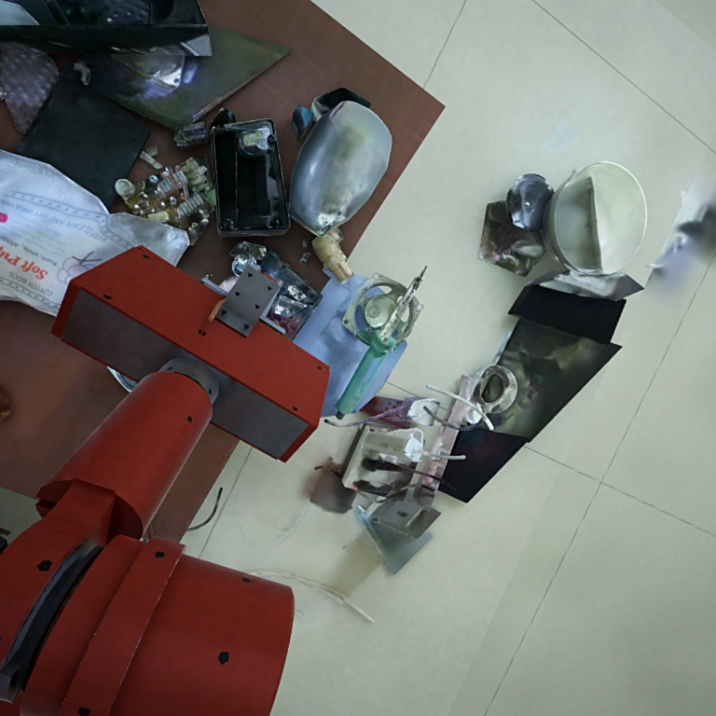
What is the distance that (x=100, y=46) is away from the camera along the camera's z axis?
0.384m

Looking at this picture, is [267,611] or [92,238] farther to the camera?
[92,238]

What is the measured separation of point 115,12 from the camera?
395 mm

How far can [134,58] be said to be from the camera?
40.3 centimetres

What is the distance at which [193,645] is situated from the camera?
5.03 inches

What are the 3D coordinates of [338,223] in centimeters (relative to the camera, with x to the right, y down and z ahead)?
(-2.0, -14.4, 43.9)

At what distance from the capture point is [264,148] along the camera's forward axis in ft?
1.398

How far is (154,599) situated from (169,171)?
418 mm

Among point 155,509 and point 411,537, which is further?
point 411,537

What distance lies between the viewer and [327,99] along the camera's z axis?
42.5 centimetres

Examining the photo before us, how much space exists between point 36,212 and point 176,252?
0.119 m

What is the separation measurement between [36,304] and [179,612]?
1.243ft

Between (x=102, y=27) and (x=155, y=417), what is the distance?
385 mm

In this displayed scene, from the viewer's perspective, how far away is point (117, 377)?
1.369 feet

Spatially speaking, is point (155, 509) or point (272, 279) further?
point (272, 279)

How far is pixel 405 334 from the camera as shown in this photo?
497 millimetres

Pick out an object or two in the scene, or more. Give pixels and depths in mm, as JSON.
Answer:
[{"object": "off-white electrical block", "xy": [383, 452], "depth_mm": 641}, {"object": "cream bowl", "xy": [614, 207], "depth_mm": 702}, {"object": "dark green triangular sheet", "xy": [226, 79], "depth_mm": 428}, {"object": "silvery-grey oval shell", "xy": [364, 146], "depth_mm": 399}, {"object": "black open box", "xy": [254, 184], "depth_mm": 444}]

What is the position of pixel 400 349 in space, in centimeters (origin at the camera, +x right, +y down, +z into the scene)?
(5.3, -1.1, 51.4)
